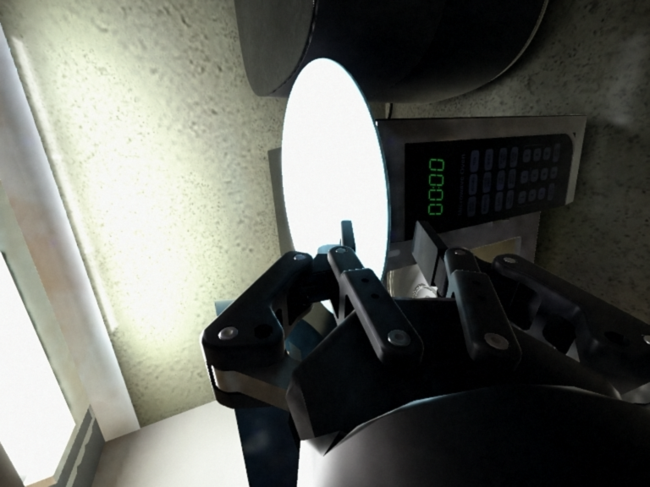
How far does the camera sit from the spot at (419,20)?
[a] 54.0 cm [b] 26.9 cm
[b]

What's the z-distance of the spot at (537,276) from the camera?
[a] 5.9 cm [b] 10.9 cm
[b]

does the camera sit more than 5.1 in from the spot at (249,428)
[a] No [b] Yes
[b]

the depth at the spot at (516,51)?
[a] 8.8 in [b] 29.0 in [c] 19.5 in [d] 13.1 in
[d]

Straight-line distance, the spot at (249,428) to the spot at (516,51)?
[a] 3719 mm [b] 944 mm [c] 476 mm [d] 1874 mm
[c]

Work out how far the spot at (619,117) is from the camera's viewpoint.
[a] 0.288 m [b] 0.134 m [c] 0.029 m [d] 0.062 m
[a]

